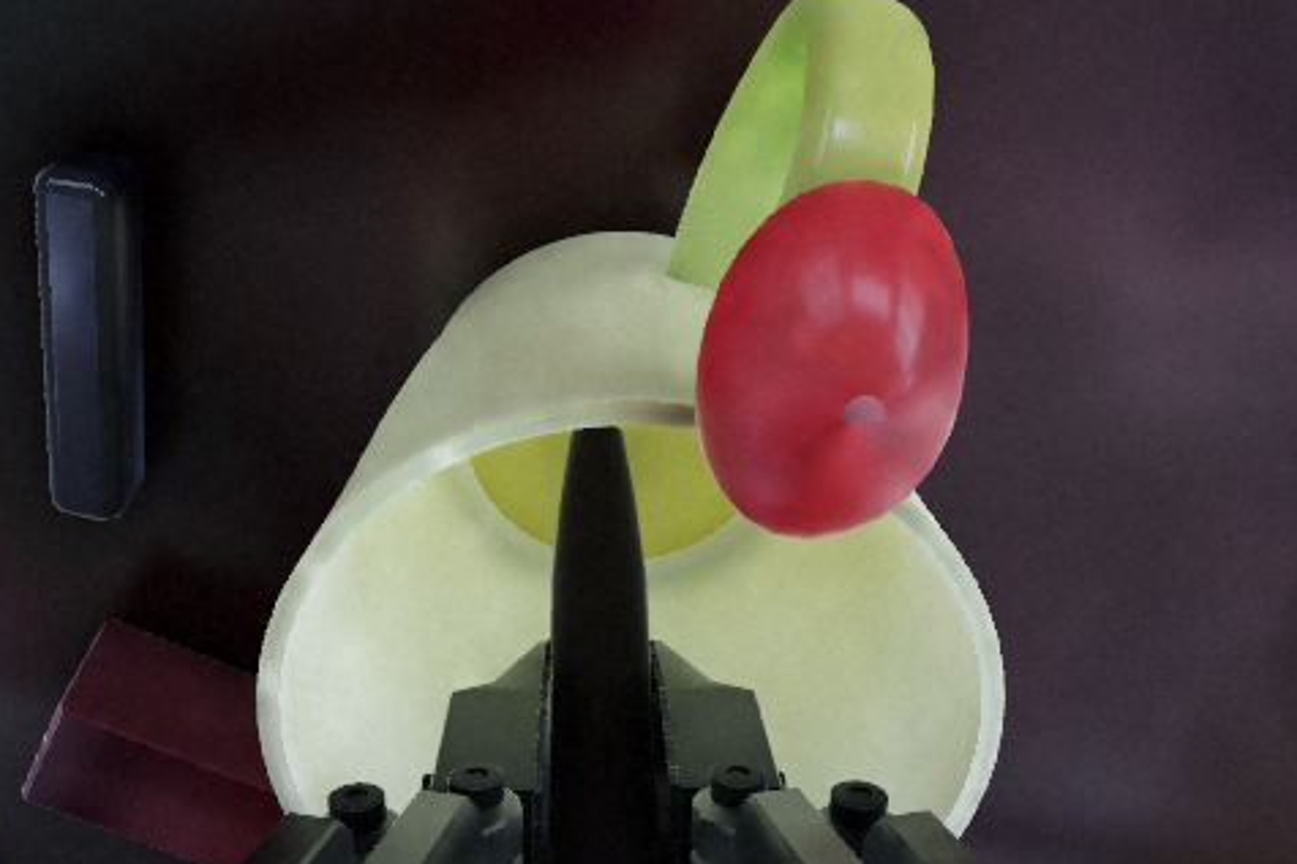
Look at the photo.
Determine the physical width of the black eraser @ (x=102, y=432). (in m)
0.016 m
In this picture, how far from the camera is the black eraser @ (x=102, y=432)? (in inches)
9.1 in
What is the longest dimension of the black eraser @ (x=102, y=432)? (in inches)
2.6 in
